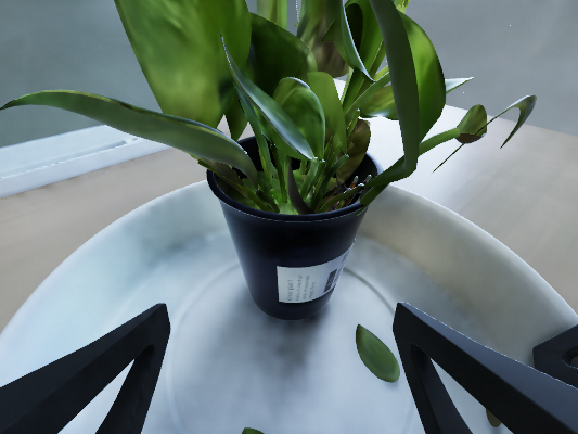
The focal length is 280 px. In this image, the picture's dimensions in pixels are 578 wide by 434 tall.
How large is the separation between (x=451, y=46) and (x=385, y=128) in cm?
40.3

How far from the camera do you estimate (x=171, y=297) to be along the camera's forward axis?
0.668ft

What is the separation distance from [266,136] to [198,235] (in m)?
0.145

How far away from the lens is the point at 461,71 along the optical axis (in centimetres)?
69.7

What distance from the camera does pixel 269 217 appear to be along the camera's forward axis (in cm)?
11.9

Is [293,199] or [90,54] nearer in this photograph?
[293,199]

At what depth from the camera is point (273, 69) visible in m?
0.134

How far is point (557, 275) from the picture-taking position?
0.782 ft

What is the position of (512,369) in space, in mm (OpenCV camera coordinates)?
(49, 34, 65)

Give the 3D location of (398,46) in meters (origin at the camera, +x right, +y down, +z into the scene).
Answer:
(0.025, -0.039, 0.066)

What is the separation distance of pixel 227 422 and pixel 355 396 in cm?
7.1

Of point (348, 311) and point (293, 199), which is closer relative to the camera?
point (293, 199)

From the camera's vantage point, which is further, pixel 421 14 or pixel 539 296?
pixel 421 14

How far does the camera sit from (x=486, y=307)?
19.0 centimetres

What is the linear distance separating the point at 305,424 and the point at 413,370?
0.083 meters

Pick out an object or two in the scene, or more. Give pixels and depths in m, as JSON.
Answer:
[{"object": "green plant", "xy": [274, 192], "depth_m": 0.159}, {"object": "fallen leaf", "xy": [375, 353], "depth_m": 0.175}]

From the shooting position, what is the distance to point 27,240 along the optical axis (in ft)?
0.836

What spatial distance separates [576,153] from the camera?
412 mm
